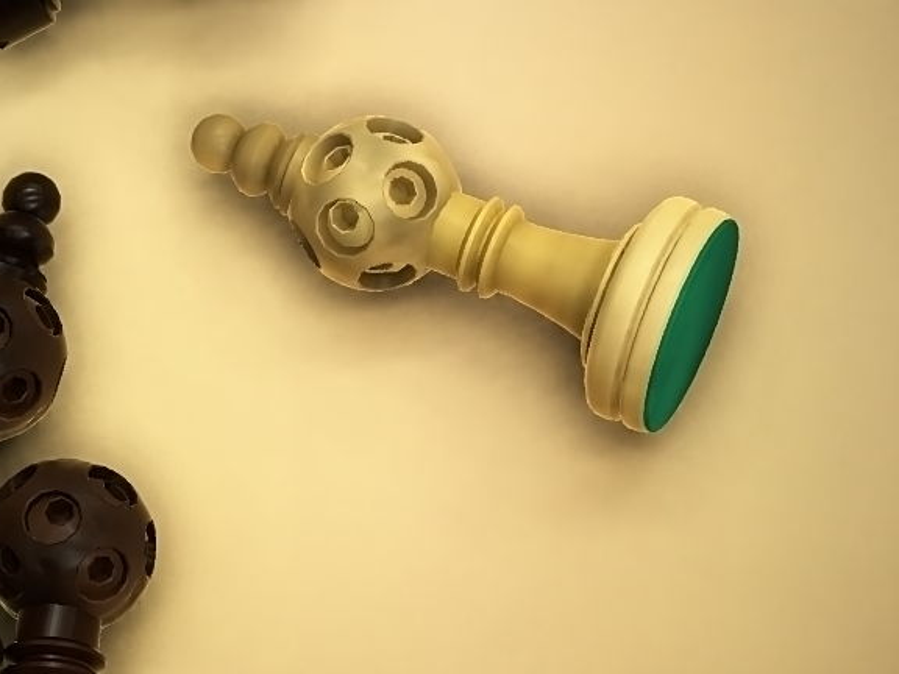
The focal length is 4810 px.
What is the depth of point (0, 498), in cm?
59.0
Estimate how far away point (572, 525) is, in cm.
60.0
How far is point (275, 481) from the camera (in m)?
0.603
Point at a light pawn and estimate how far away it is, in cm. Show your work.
Pixel: (670, 281)
Opposite edges: (195, 127), (713, 334)
Size in pixels = √((713 − 195)² + (334 − 127)²) = 558 px
True size ≈ 7.0 cm
Depth = focal length × true size / size in pixels = 4810 × 7.0 / 558 = 60.3 cm
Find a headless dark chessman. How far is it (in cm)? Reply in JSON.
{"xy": [47, 574], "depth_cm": 58.1}
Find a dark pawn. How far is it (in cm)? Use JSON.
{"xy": [2, 379], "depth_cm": 59.0}
